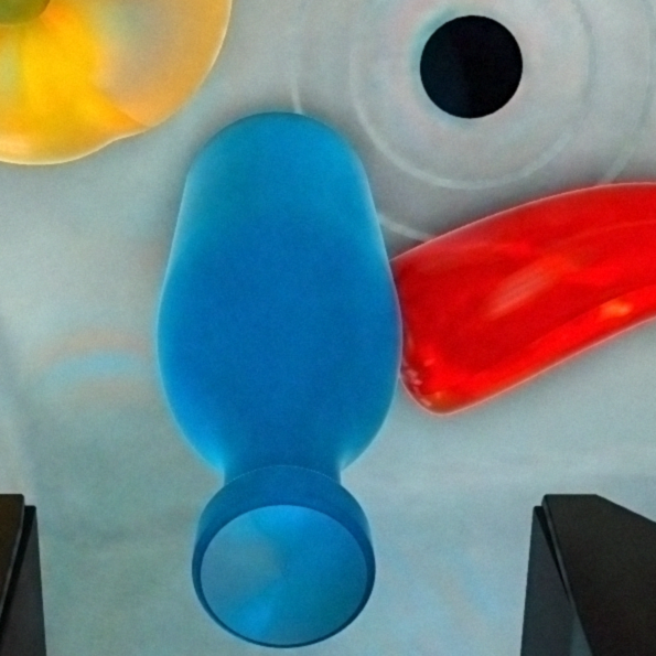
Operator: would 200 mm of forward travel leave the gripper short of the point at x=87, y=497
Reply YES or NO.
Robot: NO
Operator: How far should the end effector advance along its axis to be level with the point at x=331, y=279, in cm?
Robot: 4.0 cm
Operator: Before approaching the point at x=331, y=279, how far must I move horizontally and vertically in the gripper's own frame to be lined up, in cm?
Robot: Right 0.6 cm and up 1.6 cm
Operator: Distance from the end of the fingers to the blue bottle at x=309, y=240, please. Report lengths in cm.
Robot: 5.1 cm
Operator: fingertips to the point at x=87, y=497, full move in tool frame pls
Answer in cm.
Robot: Left 3.5 cm, down 5.7 cm and forward 11.0 cm
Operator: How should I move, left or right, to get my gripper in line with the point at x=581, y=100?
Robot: Right
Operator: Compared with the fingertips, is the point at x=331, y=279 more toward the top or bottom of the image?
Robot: Top
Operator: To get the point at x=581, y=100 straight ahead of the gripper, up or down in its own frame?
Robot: Up
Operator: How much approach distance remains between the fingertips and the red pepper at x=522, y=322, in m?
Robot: 0.081 m
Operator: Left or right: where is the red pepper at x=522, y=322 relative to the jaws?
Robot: Right
